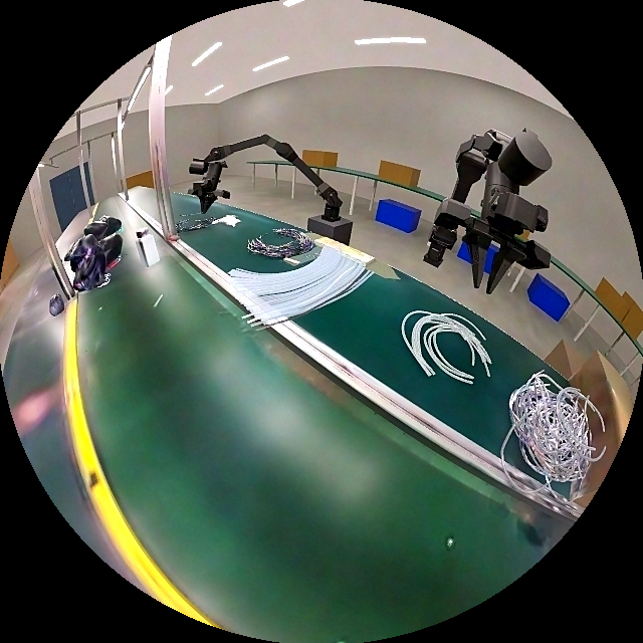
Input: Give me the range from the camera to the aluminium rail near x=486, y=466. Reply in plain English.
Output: 8.6 inches or so.
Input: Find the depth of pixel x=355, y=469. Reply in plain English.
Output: The camera is 9.6 inches from pixel x=355, y=469.
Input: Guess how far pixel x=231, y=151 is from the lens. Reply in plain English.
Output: Roughly 23.9 inches from the viewpoint.
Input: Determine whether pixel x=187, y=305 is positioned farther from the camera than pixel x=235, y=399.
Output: Yes
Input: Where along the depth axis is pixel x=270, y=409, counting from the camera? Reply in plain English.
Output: Close to 11.8 inches.
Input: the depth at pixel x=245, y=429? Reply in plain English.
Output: Estimated at 10.7 inches.
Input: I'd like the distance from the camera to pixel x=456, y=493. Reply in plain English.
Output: It's 8.3 inches away.
